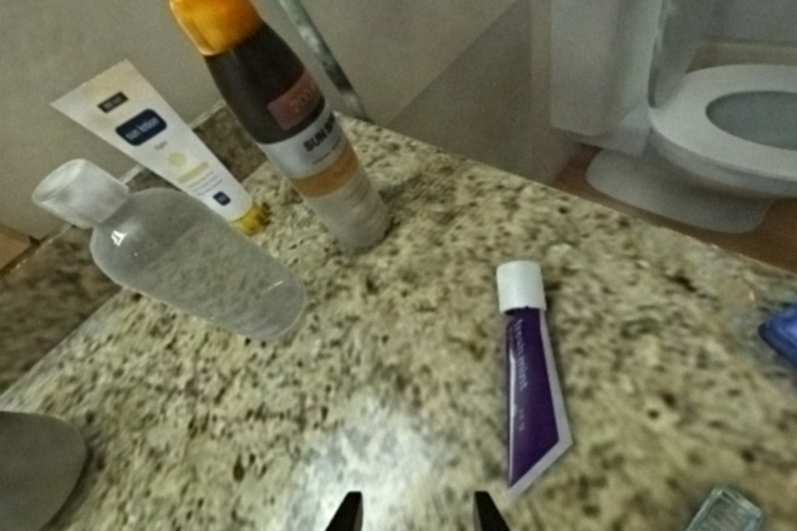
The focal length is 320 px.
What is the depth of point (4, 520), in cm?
20.0
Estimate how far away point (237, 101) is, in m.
0.170
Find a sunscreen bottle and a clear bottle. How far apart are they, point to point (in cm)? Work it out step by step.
Sunscreen bottle: at (317, 146), depth: about 19.9 cm
Clear bottle: at (168, 265), depth: about 17.0 cm
Gap in the image plane: about 10.0 cm
Depth gap = 19.9 - 17.0 = 2.9 cm
Total distance = sqrt(gap in the image plane^2 + depth gap^2) = sqrt(10.0^2 + 2.9^2) = 10.4 cm
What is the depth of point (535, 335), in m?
0.191
